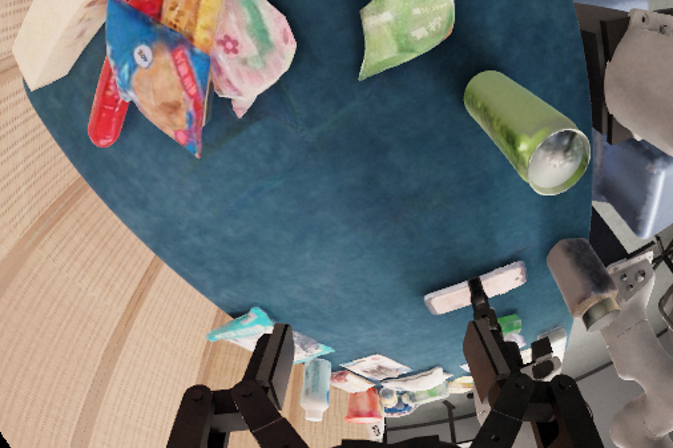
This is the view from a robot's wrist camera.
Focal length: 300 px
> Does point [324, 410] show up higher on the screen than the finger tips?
No.
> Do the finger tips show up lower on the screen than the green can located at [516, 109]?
Yes.
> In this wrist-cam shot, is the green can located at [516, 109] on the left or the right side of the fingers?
right
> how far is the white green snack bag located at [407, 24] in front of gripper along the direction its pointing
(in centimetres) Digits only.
12.4
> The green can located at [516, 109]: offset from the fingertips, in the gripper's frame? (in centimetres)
10.3 to the right, 10.8 up, 8.9 forward
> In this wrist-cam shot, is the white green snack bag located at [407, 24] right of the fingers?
Yes.
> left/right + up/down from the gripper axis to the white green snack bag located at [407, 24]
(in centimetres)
2.7 to the right, 17.2 up
